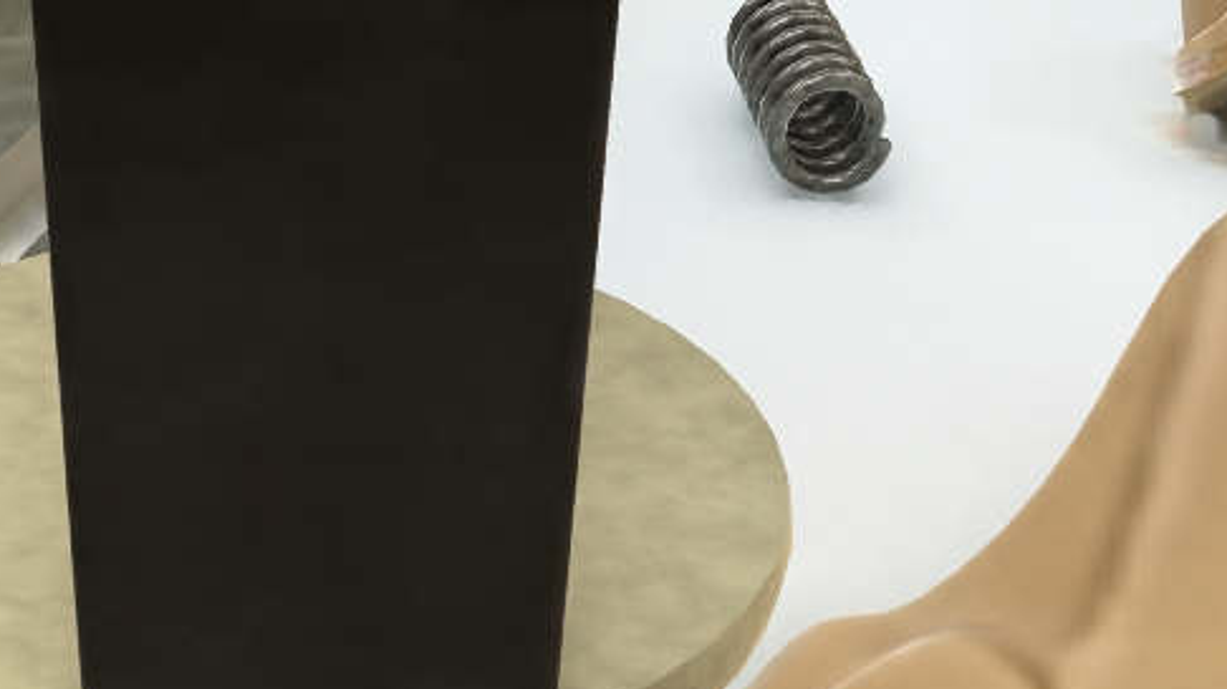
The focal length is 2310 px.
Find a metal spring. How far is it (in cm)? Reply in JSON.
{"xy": [811, 71], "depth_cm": 46.2}
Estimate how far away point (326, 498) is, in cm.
10.4
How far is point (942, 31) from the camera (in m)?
0.541
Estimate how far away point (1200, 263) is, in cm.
31.0
